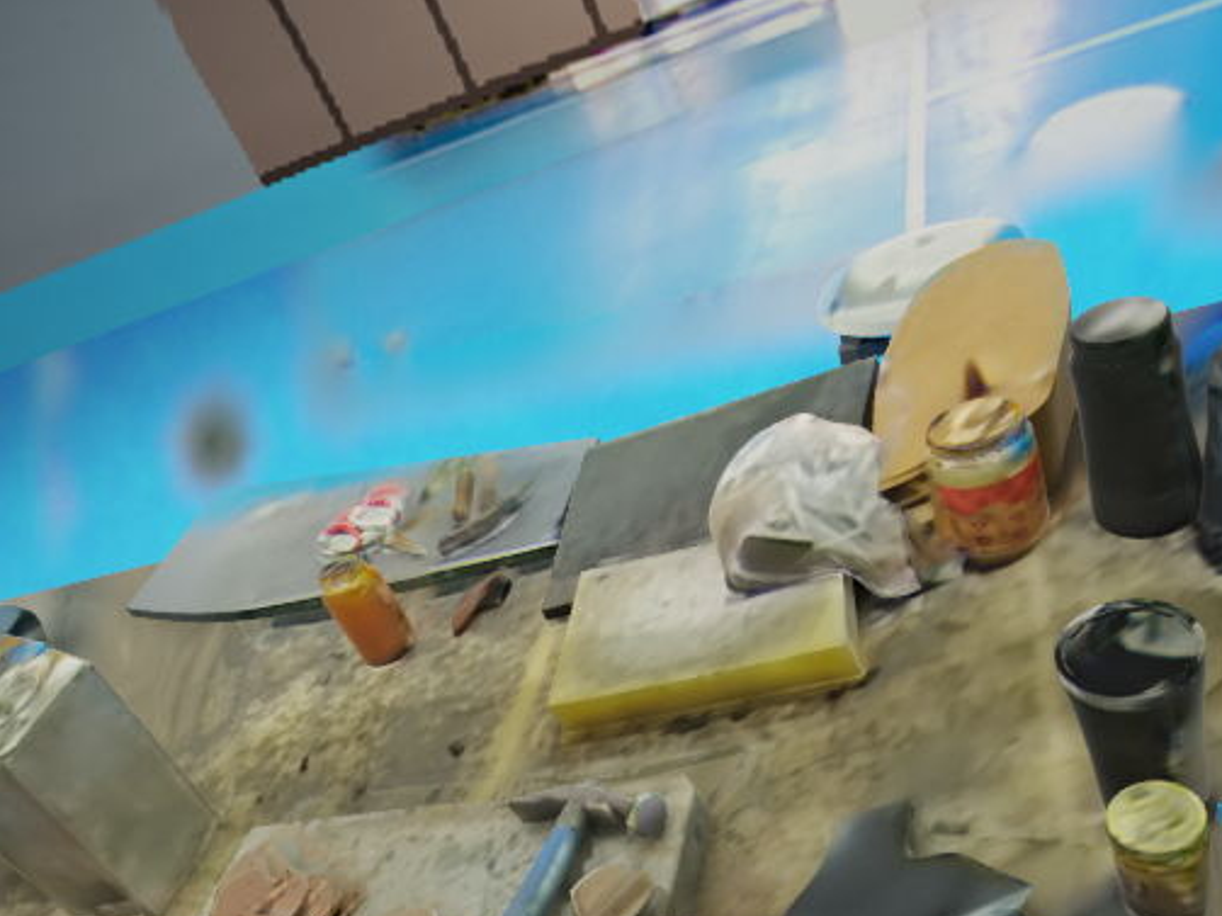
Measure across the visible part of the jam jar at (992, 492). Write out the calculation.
Real span ~ 9.2 cm
Edges: (945, 506), (1044, 478)
Span in pixels = sqrt((1044 - 945)**2 + (506 - 478)**2) = 103 px
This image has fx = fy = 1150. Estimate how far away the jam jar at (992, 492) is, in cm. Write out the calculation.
Distance = focal length * real span / span in pixels = 1150 * 9.2 / 103 = 102.7 cm
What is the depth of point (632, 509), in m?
1.35
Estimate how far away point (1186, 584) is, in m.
0.96
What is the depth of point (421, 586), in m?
1.44
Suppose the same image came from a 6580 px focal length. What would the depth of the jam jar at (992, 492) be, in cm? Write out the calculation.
Distance = focal length * real span / span in pixels = 6580 * 9.2 / 103 = 587.7 cm
